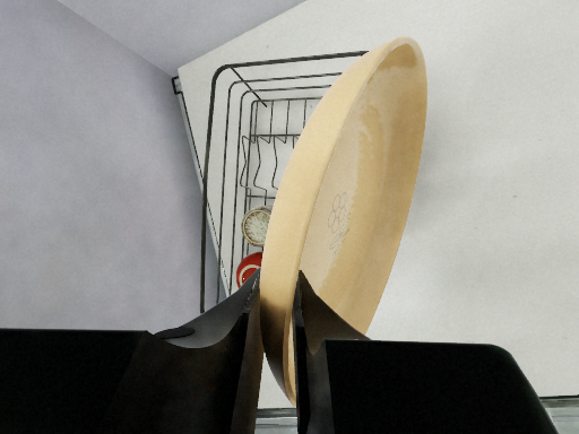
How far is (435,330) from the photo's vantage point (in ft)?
1.507

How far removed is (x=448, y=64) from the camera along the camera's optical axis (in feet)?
1.470

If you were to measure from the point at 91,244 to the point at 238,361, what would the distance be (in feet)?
1.305

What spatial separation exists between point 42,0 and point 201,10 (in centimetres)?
22.2

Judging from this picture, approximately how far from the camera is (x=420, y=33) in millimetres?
460

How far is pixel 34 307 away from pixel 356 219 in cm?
34.9

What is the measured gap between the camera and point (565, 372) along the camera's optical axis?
40.5 centimetres

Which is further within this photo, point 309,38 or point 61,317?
point 309,38

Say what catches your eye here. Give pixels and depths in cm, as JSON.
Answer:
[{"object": "yellow-orange plate", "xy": [353, 229], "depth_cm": 21.7}, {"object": "dark wire dish rack", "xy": [309, 59], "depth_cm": 40.3}]

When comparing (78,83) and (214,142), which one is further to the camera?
(214,142)

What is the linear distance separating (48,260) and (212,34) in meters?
0.477

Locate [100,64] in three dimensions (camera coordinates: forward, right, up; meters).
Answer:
(0.472, -0.305, 0.245)

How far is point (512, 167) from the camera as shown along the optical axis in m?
0.422

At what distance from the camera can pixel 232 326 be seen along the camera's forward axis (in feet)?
0.250

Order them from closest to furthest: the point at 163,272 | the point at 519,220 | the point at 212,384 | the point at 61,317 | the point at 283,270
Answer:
1. the point at 212,384
2. the point at 283,270
3. the point at 61,317
4. the point at 519,220
5. the point at 163,272

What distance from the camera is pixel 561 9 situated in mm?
401

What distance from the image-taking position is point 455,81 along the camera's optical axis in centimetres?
44.5

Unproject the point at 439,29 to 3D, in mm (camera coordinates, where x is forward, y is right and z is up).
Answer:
(451, 230, 288)
